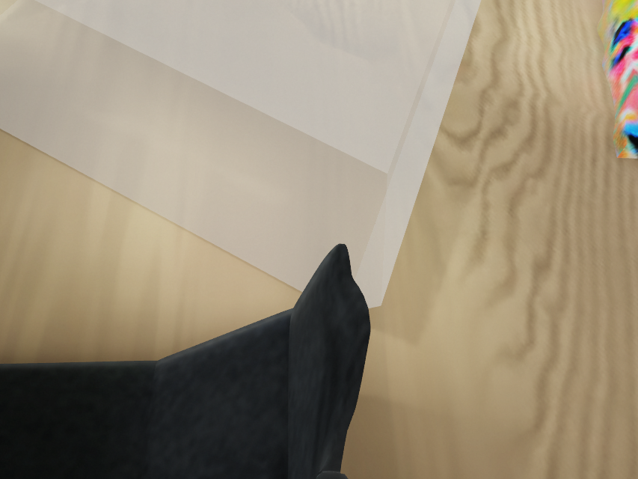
Let me know the depth of the spot at pixel column 267, row 465.
=> 0.256 m.
Camera-to-spot at pixel column 228, row 415 range?
=> 0.275 m.
how far apart the spot at pixel column 267, row 465 and the spot at pixel column 225, row 358
=> 0.049 m.
How far apart are the spot at pixel column 228, row 415 and the spot at pixel column 630, row 147 in real space, point to point?
=> 0.260 m.
i need the depth for the spot at pixel column 60, row 442
=> 0.287 m.
